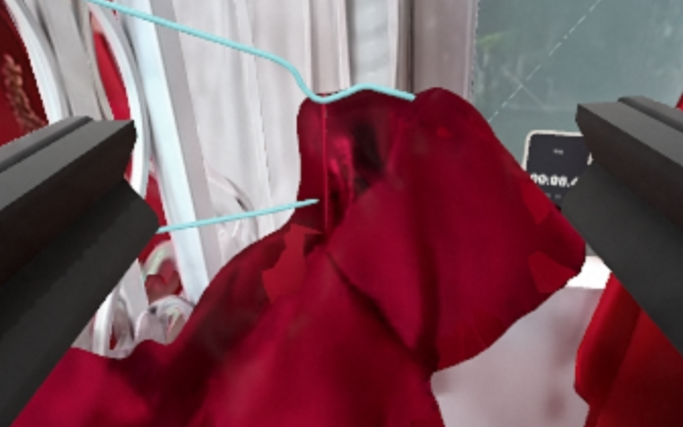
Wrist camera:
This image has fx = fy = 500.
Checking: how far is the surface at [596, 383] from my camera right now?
22.2 inches

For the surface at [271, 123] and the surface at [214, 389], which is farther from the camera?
the surface at [271, 123]

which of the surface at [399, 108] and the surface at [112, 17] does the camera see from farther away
the surface at [112, 17]

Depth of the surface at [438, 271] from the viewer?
11.2 inches

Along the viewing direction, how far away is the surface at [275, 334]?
9.9 inches

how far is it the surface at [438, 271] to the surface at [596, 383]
15.9 inches

